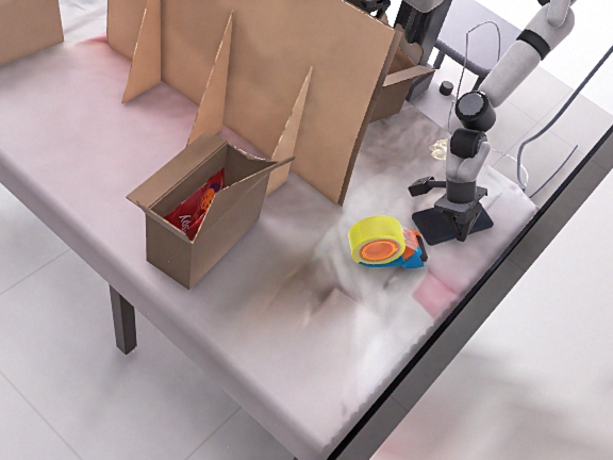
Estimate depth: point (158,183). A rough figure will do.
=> The depth is 1.1 m.
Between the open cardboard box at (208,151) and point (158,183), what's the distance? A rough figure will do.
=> I'd say 0.1 m.
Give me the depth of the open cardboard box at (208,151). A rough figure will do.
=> The depth is 1.2 m.
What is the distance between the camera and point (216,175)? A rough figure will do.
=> Depth: 1.2 m.
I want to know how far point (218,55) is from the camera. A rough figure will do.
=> About 1.2 m from the camera.
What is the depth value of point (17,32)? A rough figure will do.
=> Estimated at 1.4 m.
